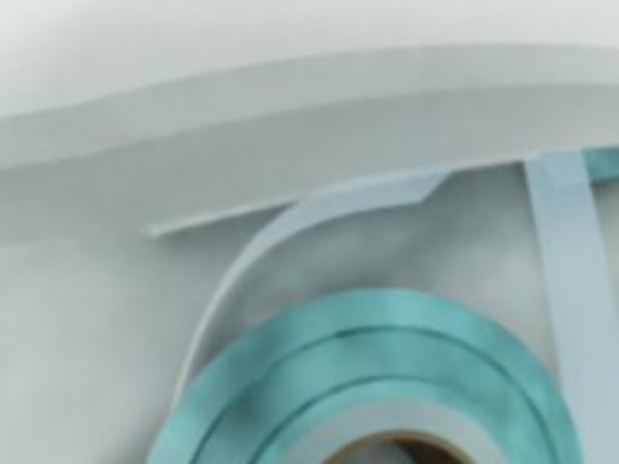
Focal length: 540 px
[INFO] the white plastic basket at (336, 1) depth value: 3.0 centimetres
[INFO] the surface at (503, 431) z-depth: 9.4 centimetres
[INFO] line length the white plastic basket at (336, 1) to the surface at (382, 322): 7.4 centimetres
